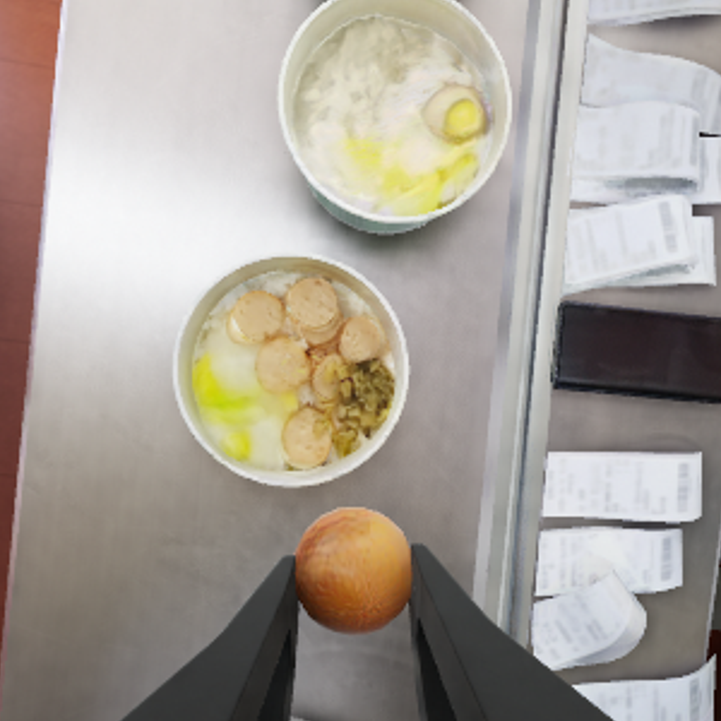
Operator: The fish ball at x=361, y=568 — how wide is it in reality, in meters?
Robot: 0.023
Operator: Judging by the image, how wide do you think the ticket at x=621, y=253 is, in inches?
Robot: 2.4
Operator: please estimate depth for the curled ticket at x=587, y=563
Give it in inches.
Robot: 17.5
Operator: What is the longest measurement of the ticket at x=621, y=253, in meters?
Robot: 0.106
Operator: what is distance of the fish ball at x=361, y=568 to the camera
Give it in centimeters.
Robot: 9.9
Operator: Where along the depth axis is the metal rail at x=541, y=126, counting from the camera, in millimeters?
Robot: 409
